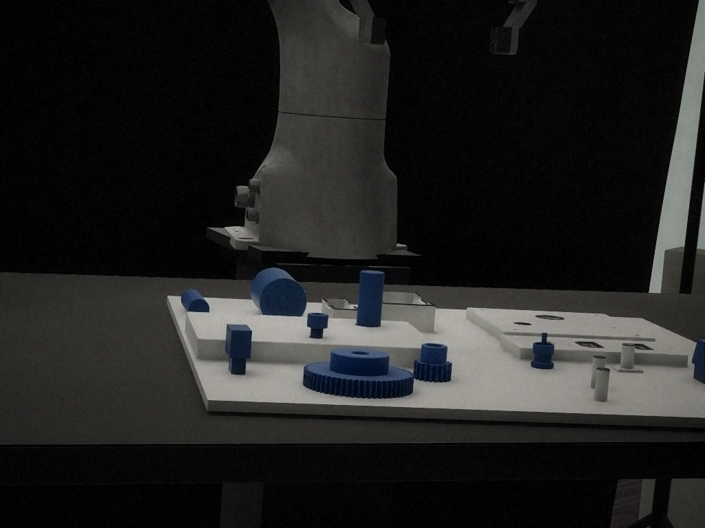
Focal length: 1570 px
What's the distance to the small blue gear @ 432,370 from the camera position?
about 92.8 cm
Distance of pixel 595,456 from camera < 40 cm? Yes or no?
no
If you measured from the camera, would pixel 18,326 or the big blue gear @ 350,373 be closer?
the big blue gear @ 350,373
